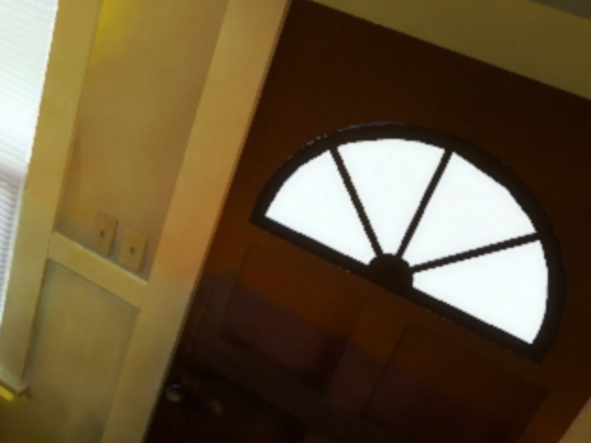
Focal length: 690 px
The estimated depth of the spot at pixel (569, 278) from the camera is 1.45 metres.
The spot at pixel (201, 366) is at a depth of 1.83 metres.
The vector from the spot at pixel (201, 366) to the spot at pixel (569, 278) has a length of 0.90 metres.
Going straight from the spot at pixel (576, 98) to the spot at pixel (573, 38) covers 0.12 metres.
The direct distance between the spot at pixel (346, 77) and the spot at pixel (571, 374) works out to 0.75 metres.
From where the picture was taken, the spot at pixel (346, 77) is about 1.46 metres away.
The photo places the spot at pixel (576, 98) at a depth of 1.34 metres.
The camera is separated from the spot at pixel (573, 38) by 1.28 metres.
